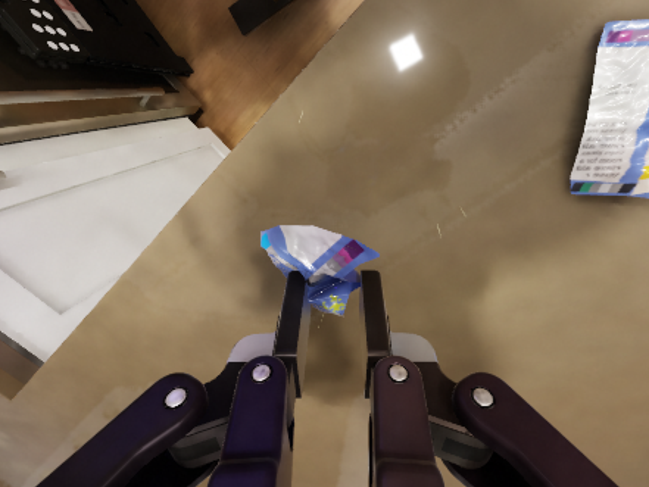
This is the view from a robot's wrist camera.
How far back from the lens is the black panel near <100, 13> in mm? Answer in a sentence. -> It's about 821 millimetres away.
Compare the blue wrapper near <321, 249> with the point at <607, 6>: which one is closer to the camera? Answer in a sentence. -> The blue wrapper near <321, 249> is closest.
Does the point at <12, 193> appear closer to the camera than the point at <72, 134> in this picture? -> Yes
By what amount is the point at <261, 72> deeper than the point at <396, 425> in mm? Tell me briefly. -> Something like 956 millimetres.
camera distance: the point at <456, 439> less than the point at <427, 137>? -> Yes
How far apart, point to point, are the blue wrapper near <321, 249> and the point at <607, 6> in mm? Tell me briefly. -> Estimated: 160 millimetres.
